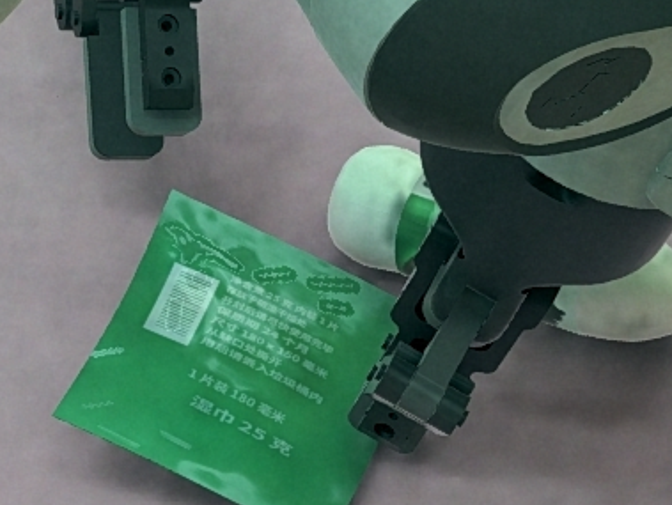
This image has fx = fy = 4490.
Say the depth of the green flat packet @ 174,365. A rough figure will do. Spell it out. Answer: Four feet.
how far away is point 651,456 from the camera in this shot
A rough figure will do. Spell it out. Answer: Four feet.
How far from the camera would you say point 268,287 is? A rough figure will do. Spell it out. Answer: Four feet.
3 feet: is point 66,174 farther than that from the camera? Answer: Yes.
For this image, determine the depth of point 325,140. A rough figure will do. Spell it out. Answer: Five feet.
